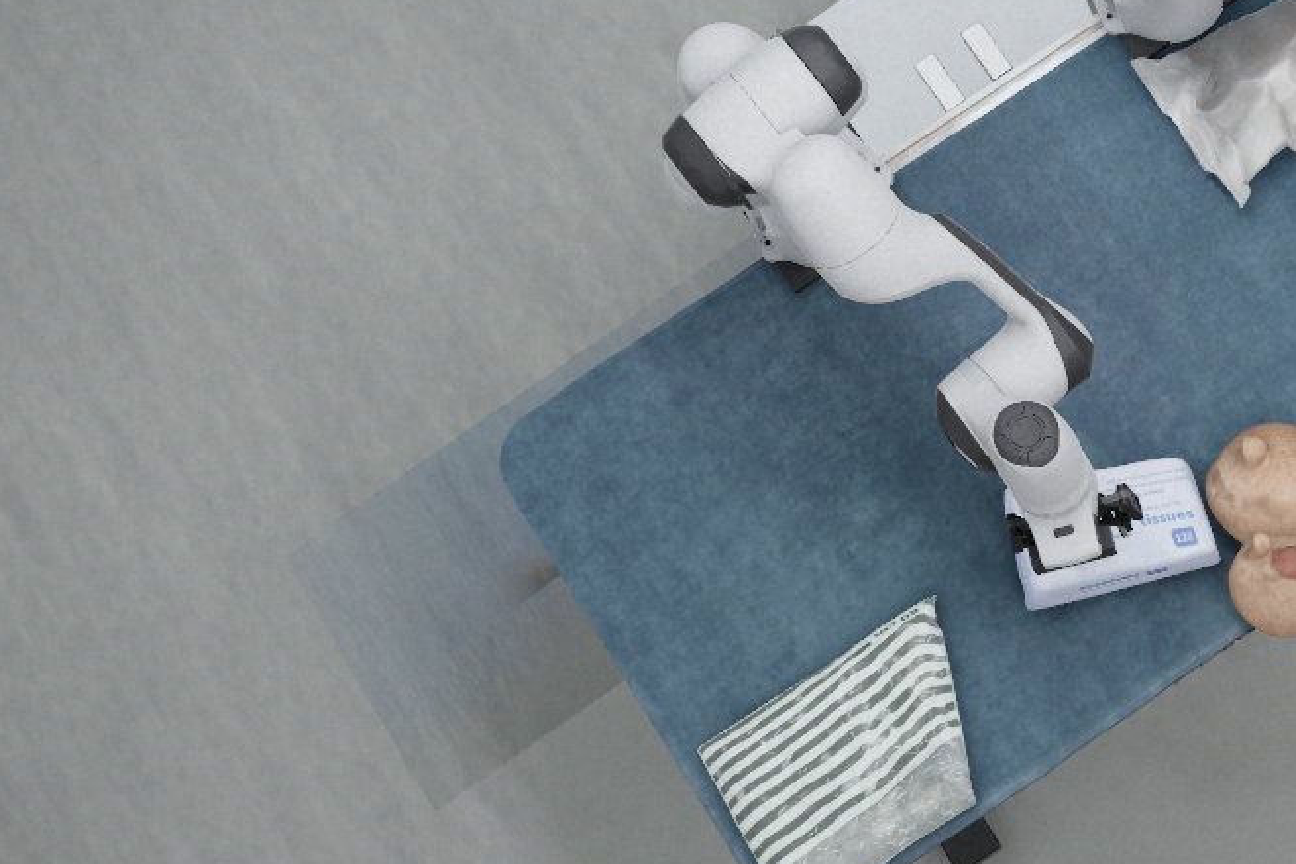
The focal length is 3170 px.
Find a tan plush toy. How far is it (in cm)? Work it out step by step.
Location: (1271, 480)
Endpoints: (1274, 422), (1274, 636)
Apparent size = 636 - 422 = 214 px
Actual size ≈ 24.0 cm
Depth = focal length · actual size / apparent size = 3170 · 24.0 / 214 = 355.5 cm
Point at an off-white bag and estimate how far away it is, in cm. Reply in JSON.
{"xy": [1261, 75], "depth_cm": 375.5}
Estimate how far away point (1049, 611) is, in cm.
367.8
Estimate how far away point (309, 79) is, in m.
4.873
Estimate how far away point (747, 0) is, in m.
4.784
